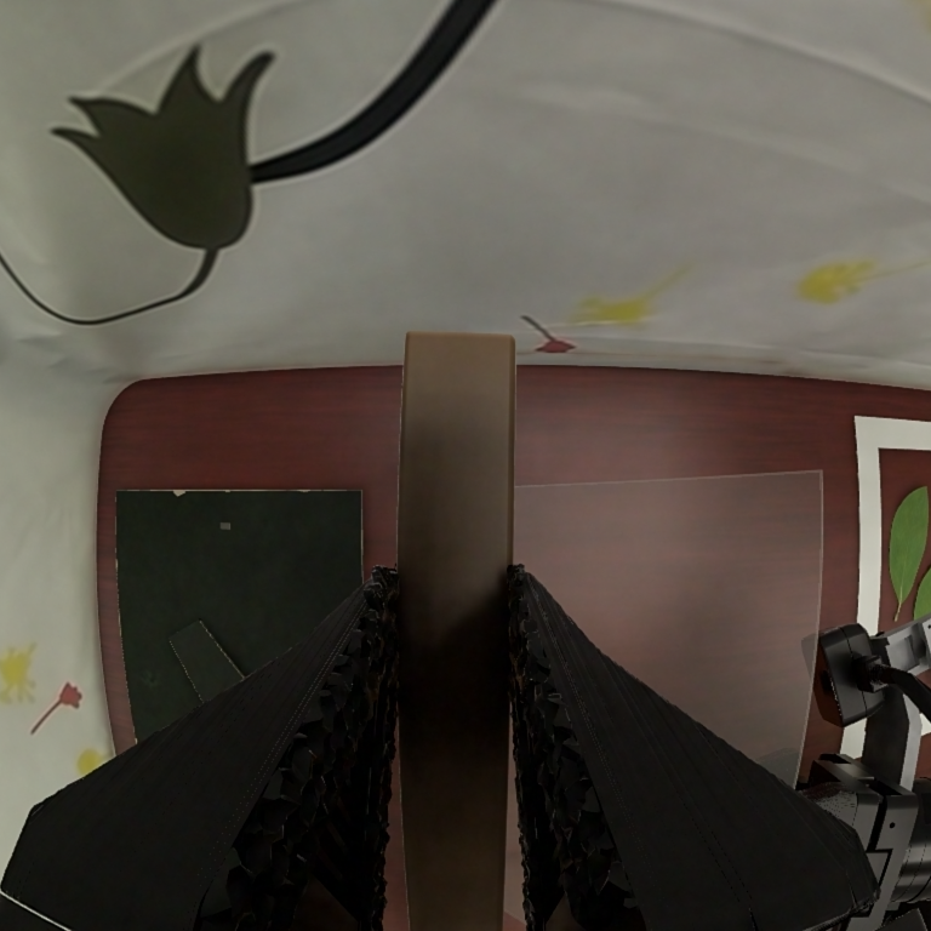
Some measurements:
To center the green leaf @ (901, 569) on the tool axis, the gripper moves 34.6 cm right and 16.1 cm down.
Compared with the jaws, the white mat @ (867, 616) is off to the right.
For the arm to point straight at the white mat, its up/down shift in the gripper's own frame is 18.8 cm down.
The approach-axis offset between the TCP and the white mat is 14.1 cm.
